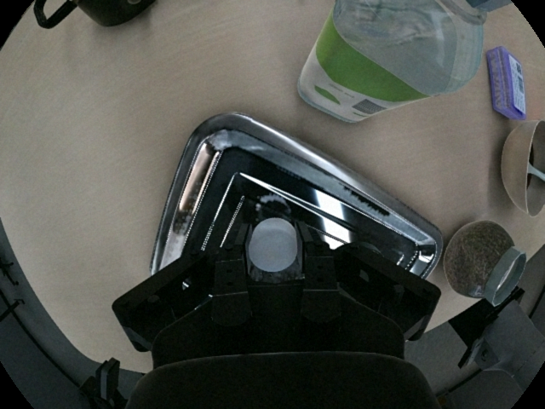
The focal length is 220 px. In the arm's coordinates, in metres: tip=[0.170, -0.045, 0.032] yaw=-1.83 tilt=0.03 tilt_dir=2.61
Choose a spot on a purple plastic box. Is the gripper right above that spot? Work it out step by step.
Purple plastic box: at (496, 103)
Spot straight below the gripper: (273, 225)
Offset right in the picture ≈ 0.259 m
Offset up in the picture ≈ 0.130 m
Picture right, in the arm's axes = (cos(yaw), sin(yaw)) = (cos(-1.83), sin(-1.83)) = (-0.256, -0.967)
Picture up, in the arm's axes = (-sin(yaw), cos(yaw)) = (0.967, -0.256)
Move = offset right × picture right + offset up × picture up = 0.259 × (-0.256, -0.967) + 0.130 × (0.967, -0.256) = (0.059, -0.284) m
Target = tip + move = (0.170, -0.045) + (0.059, -0.284) = (0.229, -0.329) m
Length of the move = √(0.059² + (-0.284)²) = 0.290 m
Lined up (within 0.02 m)? 0.290 ≥ 0.02, so no
